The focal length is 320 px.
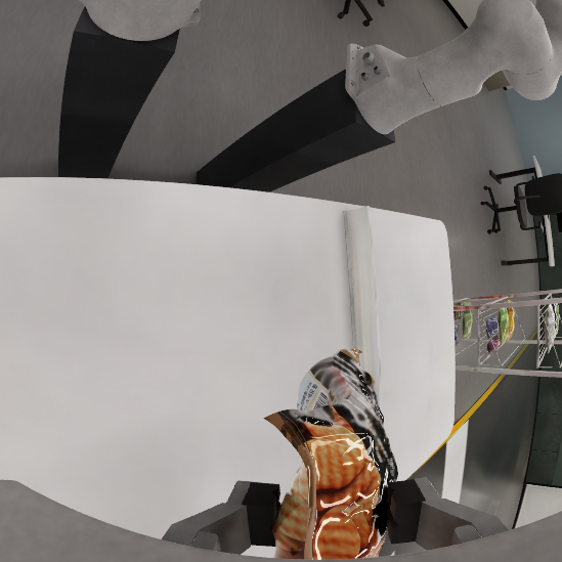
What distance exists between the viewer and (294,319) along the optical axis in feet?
1.417

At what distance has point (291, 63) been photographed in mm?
1460

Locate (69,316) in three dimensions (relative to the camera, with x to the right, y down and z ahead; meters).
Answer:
(-0.204, 0.035, 0.263)

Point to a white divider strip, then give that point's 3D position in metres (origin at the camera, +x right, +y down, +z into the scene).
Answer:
[360,306], at (0.125, 0.041, 0.494)

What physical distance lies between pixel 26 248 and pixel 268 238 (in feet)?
0.942

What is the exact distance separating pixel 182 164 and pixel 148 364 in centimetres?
98.1

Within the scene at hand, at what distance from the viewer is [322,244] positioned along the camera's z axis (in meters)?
0.473

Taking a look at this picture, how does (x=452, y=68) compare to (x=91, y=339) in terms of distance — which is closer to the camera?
(x=91, y=339)

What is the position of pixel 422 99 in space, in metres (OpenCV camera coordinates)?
(0.249, -0.331, 0.480)

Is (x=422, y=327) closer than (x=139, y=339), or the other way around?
(x=139, y=339)

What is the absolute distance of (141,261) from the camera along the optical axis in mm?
312

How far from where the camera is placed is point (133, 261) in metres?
0.307

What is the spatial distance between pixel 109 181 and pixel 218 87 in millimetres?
1168

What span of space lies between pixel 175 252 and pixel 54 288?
13.5 centimetres

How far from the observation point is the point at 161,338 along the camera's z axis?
32.0cm

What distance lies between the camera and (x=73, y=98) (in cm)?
38.0

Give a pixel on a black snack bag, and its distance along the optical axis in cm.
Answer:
(330, 401), 16.1 cm

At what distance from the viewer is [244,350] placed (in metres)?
0.382
